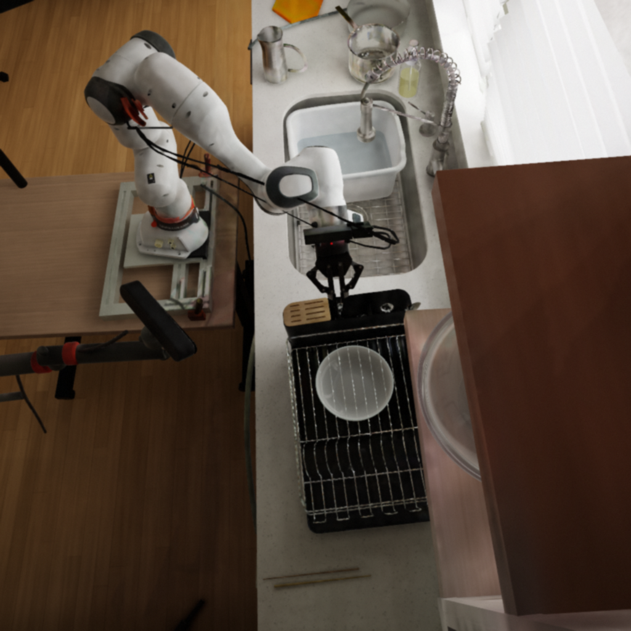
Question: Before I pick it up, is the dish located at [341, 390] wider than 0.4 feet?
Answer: Yes

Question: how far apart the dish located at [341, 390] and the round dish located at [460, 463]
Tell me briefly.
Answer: Around 2.0 feet, point to point.

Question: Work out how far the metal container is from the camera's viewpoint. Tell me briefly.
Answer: Looks like 5.9 feet.

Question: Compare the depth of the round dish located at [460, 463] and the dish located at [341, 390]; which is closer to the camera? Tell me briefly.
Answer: The round dish is closer.

